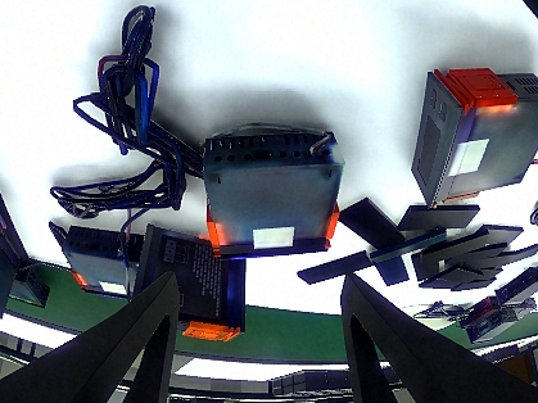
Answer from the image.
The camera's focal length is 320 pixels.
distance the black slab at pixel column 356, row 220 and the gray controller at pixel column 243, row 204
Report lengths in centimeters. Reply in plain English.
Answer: From the black slab at pixel column 356, row 220 to the gray controller at pixel column 243, row 204 it is 10.3cm.
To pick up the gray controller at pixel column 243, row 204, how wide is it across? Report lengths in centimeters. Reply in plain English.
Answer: The gray controller at pixel column 243, row 204 measures 7.2cm across.
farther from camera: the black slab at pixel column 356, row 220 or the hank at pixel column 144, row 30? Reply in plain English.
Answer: Looking at the black slab at pixel column 356, row 220 and the hank at pixel column 144, row 30, the one further back is the black slab.
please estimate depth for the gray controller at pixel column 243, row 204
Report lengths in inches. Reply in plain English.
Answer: In this image, the depth of the gray controller at pixel column 243, row 204 is roughly 6.8in.
